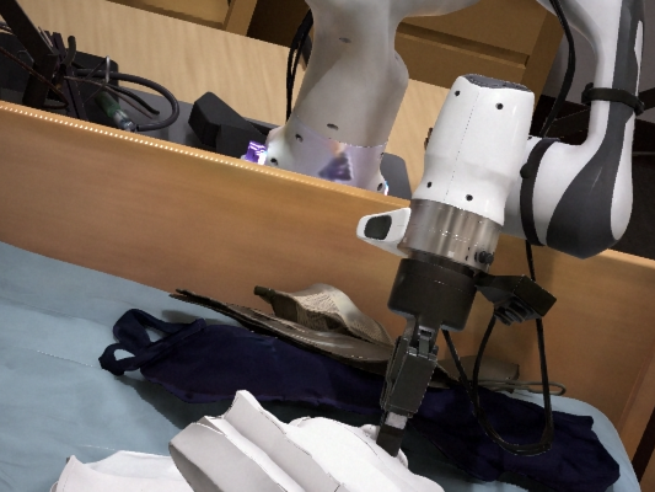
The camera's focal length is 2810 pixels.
### What's the difference between how far pixel (73, 22) is and how far the hat at (334, 337) is from the camera in cm? Leave out the unit.
80

### I'd like the distance from the camera to pixel (458, 458). (in cm) Leave out the unit.
272

### Tell me how far into the scene pixel (599, 333) sits, measured from the camera. (in cm) Leave out the unit.
295

### Please report the distance between the lens and pixel (123, 460). (in cm) Leave out the unit.
254

### How much distance separates the camera from pixel (288, 406) in cm? Leave out the unit.
274

